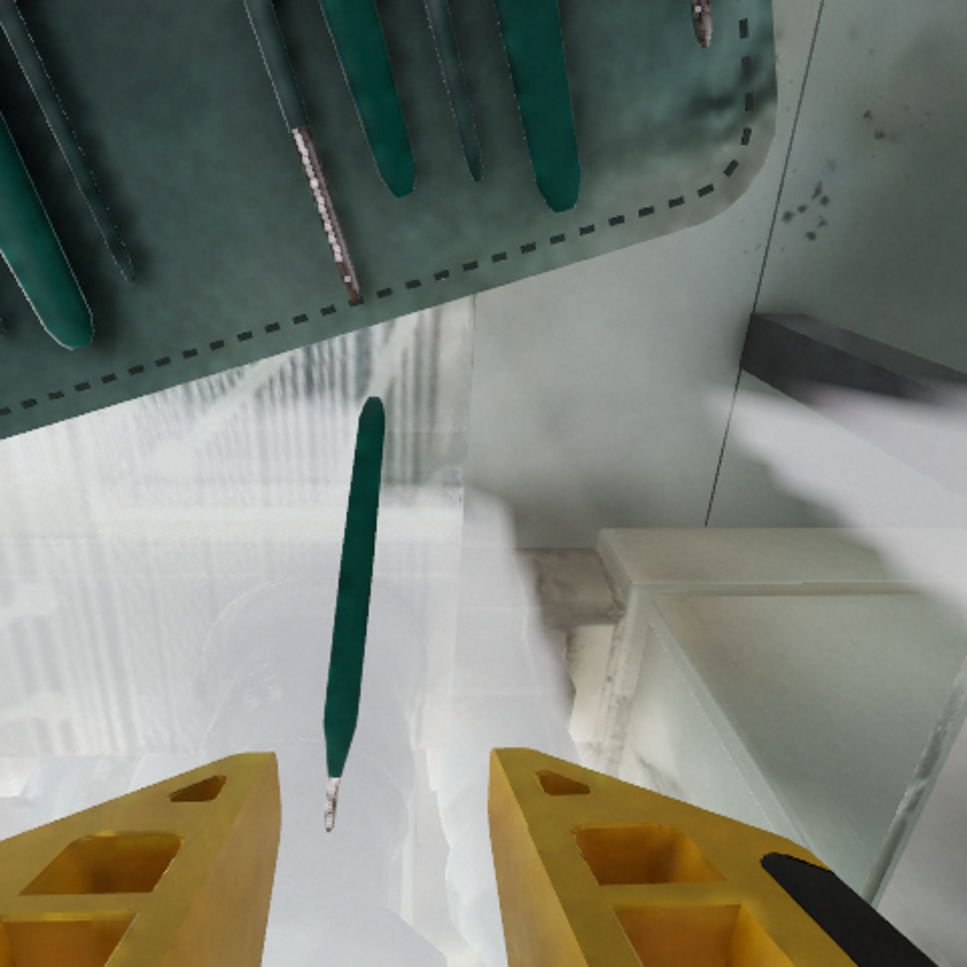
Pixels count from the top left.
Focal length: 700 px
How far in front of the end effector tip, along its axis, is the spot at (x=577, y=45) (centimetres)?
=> 2.0 centimetres.
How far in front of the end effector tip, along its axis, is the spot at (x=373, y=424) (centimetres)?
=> 2.3 centimetres.
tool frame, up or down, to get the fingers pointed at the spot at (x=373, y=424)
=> Up.
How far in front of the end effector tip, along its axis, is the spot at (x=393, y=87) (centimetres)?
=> 1.8 centimetres.
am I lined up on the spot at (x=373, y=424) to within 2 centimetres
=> No.
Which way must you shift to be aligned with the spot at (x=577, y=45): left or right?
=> Right.
